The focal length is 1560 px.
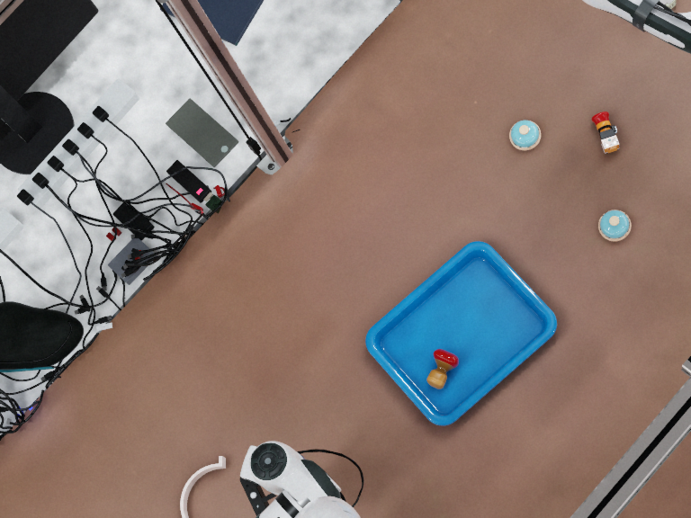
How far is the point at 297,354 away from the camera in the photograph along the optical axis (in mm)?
3288

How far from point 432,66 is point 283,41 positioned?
13.69 inches

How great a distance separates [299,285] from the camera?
131.18 inches

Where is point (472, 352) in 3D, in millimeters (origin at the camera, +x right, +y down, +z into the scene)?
(263, 192, 3217)

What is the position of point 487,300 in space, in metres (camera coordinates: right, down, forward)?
(0.295, 0.087, 3.242)

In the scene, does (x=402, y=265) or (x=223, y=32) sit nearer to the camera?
(x=402, y=265)

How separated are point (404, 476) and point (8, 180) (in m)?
1.141

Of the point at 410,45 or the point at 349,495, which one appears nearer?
the point at 349,495

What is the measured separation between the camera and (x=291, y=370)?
3.281 meters

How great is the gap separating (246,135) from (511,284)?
64.0 cm

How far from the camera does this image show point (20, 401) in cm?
338.1

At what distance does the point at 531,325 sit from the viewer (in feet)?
10.531

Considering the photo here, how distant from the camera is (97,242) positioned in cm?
345.5

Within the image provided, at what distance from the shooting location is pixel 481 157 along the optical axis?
3338 millimetres

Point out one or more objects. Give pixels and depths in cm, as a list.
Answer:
- white curved bracket (217,466): 322.1 cm
- blue tray (507,317): 322.4 cm
- blue bell (527,131): 329.4 cm

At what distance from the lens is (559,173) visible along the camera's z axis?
329.6 centimetres

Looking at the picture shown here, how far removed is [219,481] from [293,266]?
0.482 m
